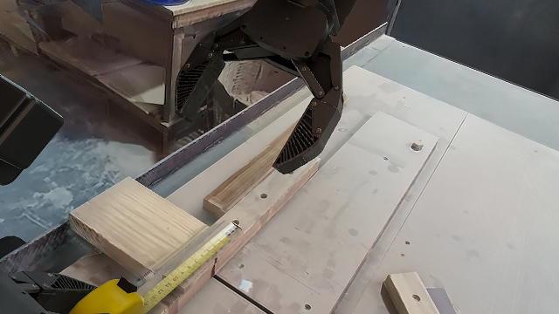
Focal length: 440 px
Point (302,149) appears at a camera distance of 14.4 in.
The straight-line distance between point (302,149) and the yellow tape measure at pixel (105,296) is 7.7 in.
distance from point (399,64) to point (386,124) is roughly 15.7 in
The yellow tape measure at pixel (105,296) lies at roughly 13.4 in from the camera.
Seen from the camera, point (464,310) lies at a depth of 20.5 in.
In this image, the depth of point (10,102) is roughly 7.4 in.
